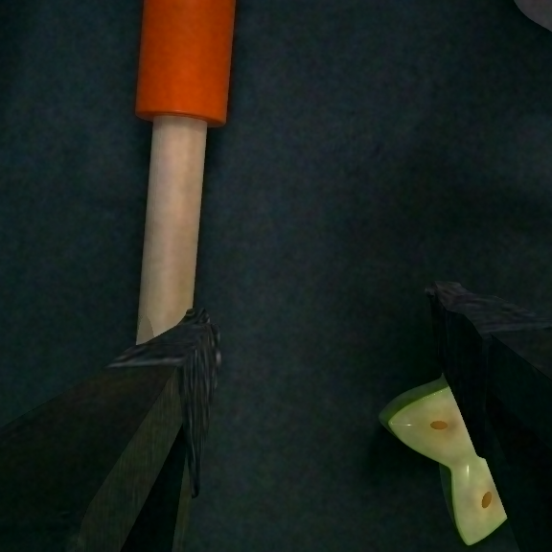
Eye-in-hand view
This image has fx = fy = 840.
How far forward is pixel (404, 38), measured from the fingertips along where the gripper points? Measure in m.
About 0.077 m.
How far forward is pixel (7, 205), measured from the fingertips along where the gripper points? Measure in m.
About 0.053 m.
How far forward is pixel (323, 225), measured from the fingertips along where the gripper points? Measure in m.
About 0.052 m.
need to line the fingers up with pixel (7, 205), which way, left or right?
For pixel (7, 205), it's left.
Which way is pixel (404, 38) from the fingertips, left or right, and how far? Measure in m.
I'd say 0.025 m to the right.
